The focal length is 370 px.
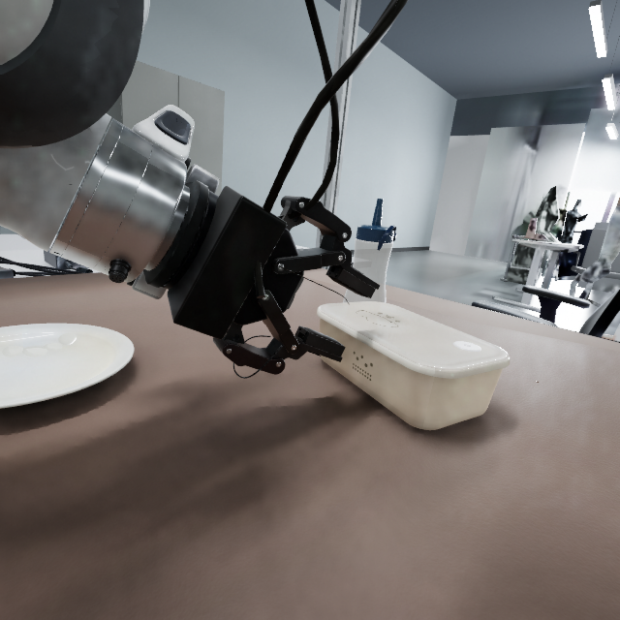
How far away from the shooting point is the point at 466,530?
229 millimetres

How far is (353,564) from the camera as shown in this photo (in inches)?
7.87

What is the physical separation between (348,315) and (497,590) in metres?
0.27

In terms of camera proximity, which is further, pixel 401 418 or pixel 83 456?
pixel 401 418

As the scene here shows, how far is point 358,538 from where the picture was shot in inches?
8.51

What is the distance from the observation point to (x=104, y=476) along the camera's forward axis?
242 millimetres

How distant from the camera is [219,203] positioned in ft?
0.78

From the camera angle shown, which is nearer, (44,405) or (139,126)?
(139,126)

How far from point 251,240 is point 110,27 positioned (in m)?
0.12

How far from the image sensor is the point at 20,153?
6.93 inches

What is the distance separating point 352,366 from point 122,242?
0.838 feet

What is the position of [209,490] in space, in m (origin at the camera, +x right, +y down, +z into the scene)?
(-0.064, 0.116, 0.239)

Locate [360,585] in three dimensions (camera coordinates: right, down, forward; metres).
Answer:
(0.026, 0.139, 0.189)

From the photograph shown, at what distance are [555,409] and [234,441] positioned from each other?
335 mm

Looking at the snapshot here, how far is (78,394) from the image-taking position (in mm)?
330

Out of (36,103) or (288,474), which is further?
(288,474)

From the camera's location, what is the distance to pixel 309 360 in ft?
1.48
